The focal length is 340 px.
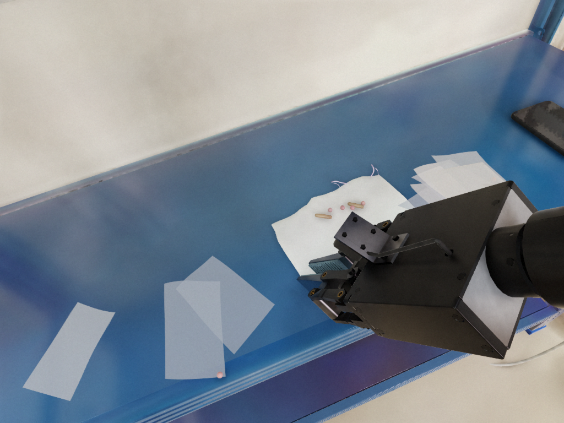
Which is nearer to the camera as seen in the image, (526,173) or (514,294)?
(514,294)

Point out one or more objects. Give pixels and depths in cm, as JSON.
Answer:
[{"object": "black phone", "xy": [546, 118], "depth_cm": 50.7}, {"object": "translucent bag", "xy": [203, 329], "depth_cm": 37.4}]

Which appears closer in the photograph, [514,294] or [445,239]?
[514,294]

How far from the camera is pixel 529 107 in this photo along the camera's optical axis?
52.6 cm

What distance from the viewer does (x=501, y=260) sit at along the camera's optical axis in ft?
0.540

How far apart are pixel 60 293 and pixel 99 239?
0.086 meters

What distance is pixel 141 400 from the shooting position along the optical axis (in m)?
0.345

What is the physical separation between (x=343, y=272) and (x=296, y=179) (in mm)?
252

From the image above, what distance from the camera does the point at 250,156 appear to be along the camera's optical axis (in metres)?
0.554

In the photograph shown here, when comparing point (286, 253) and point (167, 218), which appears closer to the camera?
point (286, 253)

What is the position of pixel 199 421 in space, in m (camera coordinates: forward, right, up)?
(0.818, -0.201, -0.511)

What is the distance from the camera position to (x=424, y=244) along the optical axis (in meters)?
0.195

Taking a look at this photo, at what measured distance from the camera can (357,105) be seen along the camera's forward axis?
0.600 metres

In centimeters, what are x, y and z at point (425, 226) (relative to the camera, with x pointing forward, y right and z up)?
(22.9, 9.8, -1.0)

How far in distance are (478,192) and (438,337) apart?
0.306 feet

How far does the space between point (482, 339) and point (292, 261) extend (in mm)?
271

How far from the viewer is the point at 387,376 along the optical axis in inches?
32.46

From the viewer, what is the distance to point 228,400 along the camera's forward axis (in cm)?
83.8
